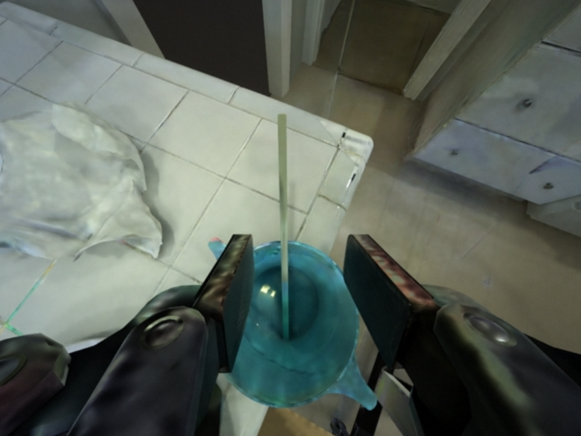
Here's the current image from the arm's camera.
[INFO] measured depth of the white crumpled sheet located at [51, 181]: 0.16m
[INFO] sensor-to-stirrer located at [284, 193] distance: 0.12m
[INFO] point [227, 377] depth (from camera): 0.11m
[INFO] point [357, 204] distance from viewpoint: 1.22m
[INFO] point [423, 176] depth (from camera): 1.29m
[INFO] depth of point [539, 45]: 0.63m
